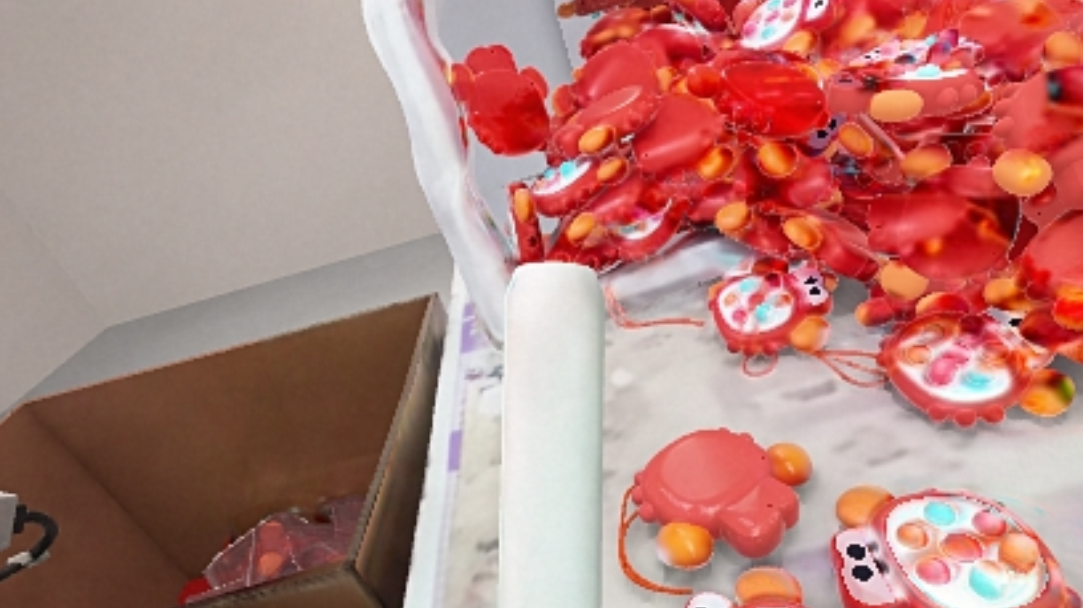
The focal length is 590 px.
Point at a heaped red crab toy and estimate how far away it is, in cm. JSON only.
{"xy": [938, 213], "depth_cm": 43.3}
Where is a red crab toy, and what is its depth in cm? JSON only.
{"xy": [954, 564], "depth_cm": 28.3}
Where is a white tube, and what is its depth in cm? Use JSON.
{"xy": [566, 465], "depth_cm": 8.4}
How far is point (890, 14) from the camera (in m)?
0.57
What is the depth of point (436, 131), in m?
0.50
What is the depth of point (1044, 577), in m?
0.27
